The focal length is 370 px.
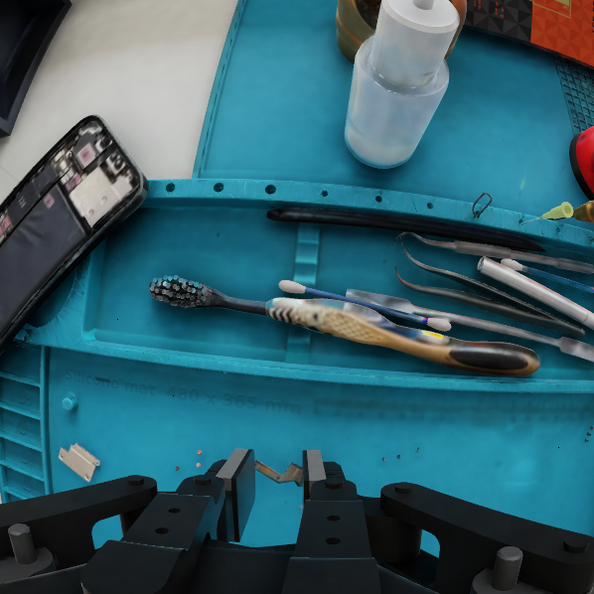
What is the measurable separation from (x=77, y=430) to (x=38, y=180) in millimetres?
140

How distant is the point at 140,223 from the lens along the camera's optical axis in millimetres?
175

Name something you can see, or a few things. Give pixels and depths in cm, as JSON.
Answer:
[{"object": "dark organizer box", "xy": [0, 42], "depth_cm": 17.8}, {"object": "craft knife", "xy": [512, 279], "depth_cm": 15.5}, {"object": "toothbrush", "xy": [427, 347], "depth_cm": 14.9}, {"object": "small bracket", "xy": [295, 475], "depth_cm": 12.9}, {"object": "swab", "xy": [305, 290], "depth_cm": 16.2}]

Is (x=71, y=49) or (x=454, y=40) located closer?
(x=454, y=40)

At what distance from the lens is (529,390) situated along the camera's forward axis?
0.146 metres

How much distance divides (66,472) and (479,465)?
0.224 m

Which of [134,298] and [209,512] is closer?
[209,512]

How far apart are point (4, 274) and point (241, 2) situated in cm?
22.3

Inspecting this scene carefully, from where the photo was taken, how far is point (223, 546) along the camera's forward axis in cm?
5.8

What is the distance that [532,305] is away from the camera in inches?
6.35

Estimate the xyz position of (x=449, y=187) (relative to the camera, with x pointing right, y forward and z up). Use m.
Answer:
(0.077, 0.170, 0.057)

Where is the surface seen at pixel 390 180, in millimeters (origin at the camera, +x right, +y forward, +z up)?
(46, 171, 58)

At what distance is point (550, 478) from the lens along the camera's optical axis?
150mm

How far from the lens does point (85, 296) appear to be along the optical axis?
0.161m

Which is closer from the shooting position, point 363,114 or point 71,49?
point 363,114

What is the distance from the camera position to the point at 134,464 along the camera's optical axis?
16.1 cm

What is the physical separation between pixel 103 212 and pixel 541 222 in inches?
8.53

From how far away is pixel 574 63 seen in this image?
0.580 ft
